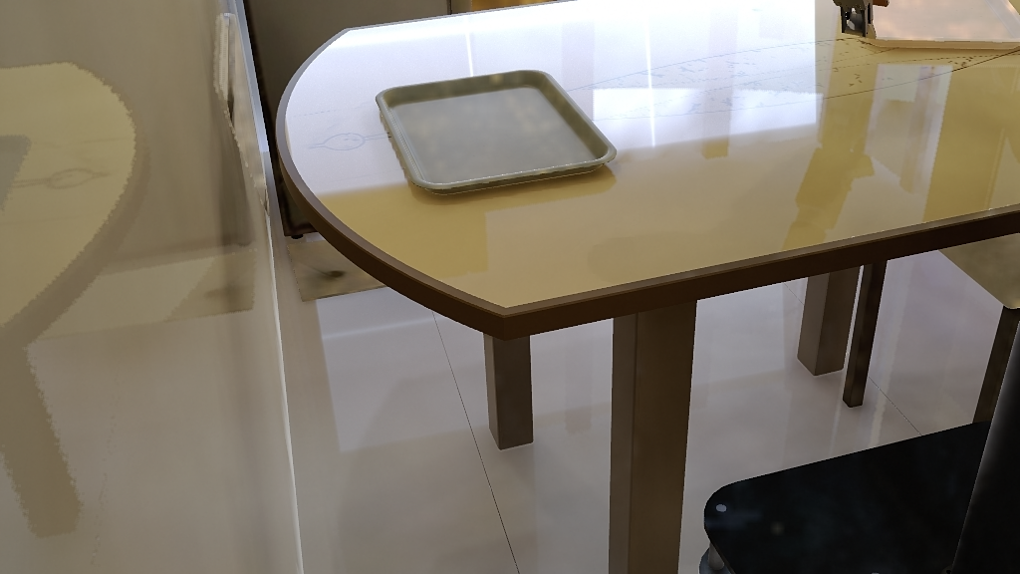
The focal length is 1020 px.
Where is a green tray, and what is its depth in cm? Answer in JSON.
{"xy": [499, 108], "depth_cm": 128.1}
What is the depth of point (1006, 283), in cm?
144.6
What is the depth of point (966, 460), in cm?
129.4
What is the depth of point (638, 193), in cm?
107.5
